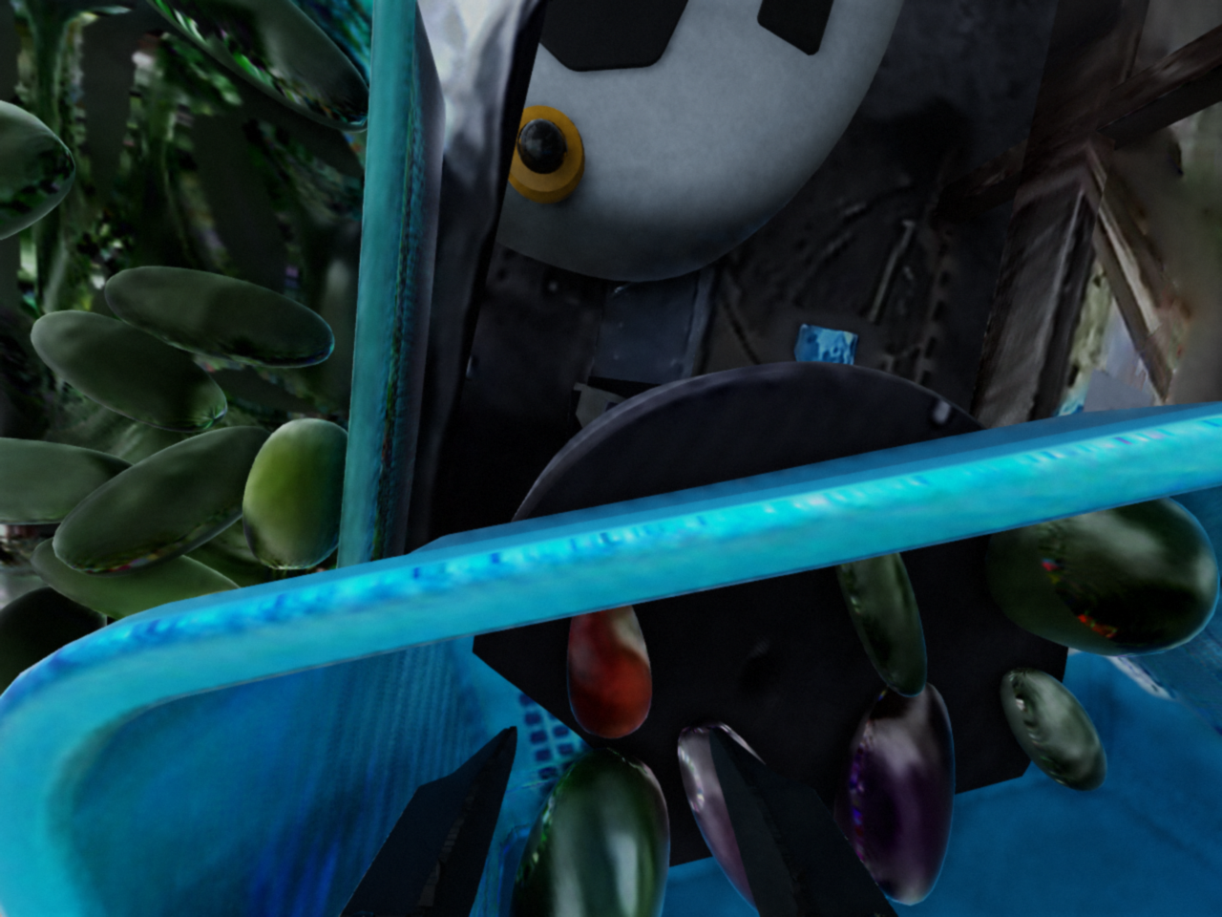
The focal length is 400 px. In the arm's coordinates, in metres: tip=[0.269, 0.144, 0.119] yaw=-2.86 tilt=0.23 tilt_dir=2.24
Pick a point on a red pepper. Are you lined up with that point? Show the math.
Red pepper: at (598, 678)
Going straight down, the gripper lands at: (606, 665)
Offset right in the image ≈ -0.003 m
Offset up in the image ≈ -0.004 m
Image right, in the arm's axes = (cos(yaw), sin(yaw)) = (cos(-2.86), sin(-2.86)) = (-0.961, -0.278)
Image up, in the arm's axes = (-sin(yaw), cos(yaw)) = (0.278, -0.961)
Move = offset right · image right + offset up · image up = -0.003 · (-0.961, -0.278) + (-0.004) · (0.278, -0.961) = (0.002, 0.005) m
New position = tip + move = (0.269, 0.144) + (0.002, 0.005) = (0.271, 0.149) m
Distance to move = √(0.002² + 0.005²) = 0.005 m
Lined up (within 0.02 m)? 0.005 < 0.02, so yes
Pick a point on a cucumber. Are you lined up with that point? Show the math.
Cucumber: at (880, 592)
Going straight down, the gripper lands at: (606, 665)
Offset right in the image ≈ 0.111 m
Offset up in the image ≈ 0.022 m
Image right, in the arm's axes = (cos(yaw), sin(yaw)) = (cos(-2.86), sin(-2.86)) = (-0.961, -0.278)
Image up, in the arm's axes = (-sin(yaw), cos(yaw)) = (0.278, -0.961)
Move = offset right · image right + offset up · image up = 0.111 · (-0.961, -0.278) + 0.022 · (0.278, -0.961) = (-0.101, -0.052) m
New position = tip + move = (0.269, 0.144) + (-0.101, -0.052) = (0.168, 0.092) m
Distance to move = √((-0.101)² + (-0.052)²) = 0.114 m
Lined up (within 0.02 m)? 0.114 ≥ 0.02, so no
